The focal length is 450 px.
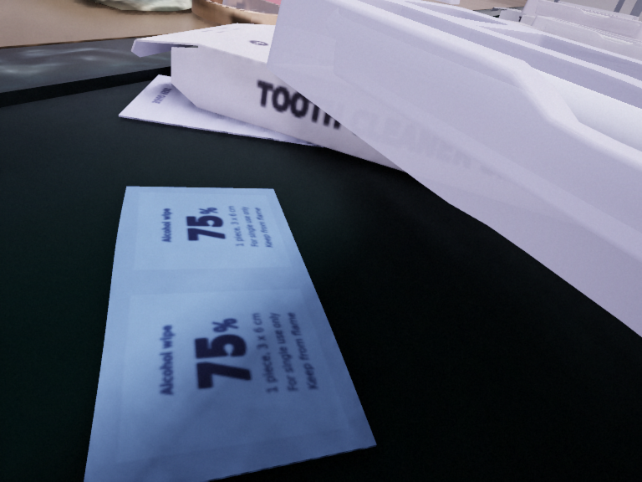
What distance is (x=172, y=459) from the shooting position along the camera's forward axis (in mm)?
74

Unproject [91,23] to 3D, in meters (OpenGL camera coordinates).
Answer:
(-0.151, 0.143, -0.298)

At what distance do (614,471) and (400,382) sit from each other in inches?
1.75

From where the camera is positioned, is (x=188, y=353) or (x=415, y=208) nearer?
(x=188, y=353)

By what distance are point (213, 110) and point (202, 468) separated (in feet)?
0.551

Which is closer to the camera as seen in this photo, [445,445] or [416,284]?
[445,445]

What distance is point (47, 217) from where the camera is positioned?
0.126m

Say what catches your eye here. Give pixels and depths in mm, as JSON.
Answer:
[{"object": "blue sachet", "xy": [227, 392], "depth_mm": 85}]

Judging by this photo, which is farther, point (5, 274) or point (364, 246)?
point (364, 246)

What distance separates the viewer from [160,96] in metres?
0.218

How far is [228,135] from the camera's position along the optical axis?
0.199 m

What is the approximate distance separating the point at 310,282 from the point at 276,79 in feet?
0.354

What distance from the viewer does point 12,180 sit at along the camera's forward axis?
5.47 inches

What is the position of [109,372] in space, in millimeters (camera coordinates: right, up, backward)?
(-40, -25, -85)

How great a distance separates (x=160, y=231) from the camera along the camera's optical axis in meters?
0.124

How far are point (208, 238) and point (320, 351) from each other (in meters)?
0.048

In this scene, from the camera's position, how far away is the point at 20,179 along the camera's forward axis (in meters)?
0.140

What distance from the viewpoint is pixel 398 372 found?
102 mm
